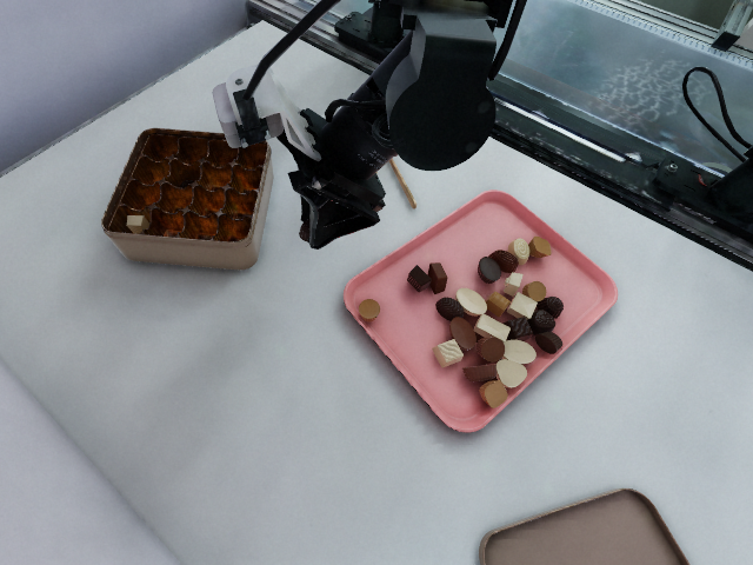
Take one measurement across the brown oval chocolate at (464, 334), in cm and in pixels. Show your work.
True span: about 3.9 cm
Edges: (450, 321), (475, 345)
Span in pixels = sqrt((475 - 450)^2 + (345 - 321)^2) = 35 px
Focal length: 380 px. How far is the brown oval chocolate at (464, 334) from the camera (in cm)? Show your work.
Depth = focal length * true span / span in pixels = 380 * 3.9 / 35 = 42.3 cm
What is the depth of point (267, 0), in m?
0.811
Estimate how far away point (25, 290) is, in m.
0.475
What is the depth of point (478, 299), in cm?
47.0
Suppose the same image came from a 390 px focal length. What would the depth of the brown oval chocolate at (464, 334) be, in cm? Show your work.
Depth = focal length * true span / span in pixels = 390 * 3.9 / 35 = 43.5 cm
